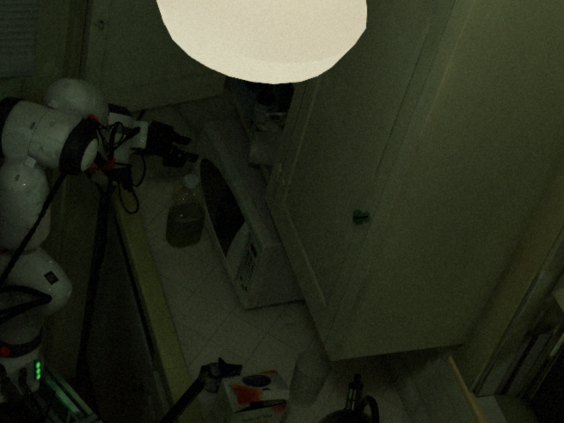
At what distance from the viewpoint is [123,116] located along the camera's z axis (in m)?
2.578

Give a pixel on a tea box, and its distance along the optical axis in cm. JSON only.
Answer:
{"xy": [250, 401], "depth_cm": 254.7}

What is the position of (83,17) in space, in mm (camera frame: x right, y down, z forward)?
(-482, -471, 2785)

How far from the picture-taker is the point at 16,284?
2343 millimetres

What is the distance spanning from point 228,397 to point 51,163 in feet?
2.353

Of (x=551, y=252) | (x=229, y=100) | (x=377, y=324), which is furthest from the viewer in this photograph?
(x=229, y=100)

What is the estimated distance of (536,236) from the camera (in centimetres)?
226.6

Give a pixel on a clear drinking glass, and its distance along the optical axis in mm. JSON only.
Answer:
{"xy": [310, 371], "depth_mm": 2772}

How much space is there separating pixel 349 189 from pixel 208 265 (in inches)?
31.96

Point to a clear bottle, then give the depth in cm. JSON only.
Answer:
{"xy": [183, 236], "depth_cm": 301.6}

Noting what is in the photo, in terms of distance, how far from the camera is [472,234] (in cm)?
226.1

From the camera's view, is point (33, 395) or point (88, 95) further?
point (33, 395)

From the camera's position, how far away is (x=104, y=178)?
2563 millimetres

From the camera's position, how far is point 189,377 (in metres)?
2.754

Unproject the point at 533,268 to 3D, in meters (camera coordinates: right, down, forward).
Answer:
(0.500, 0.114, 2.285)

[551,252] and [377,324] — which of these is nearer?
[551,252]

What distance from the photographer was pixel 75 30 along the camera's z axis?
2839 millimetres

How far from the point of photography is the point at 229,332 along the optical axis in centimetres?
288.1

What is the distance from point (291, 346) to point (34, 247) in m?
0.836

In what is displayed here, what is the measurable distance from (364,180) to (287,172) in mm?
388
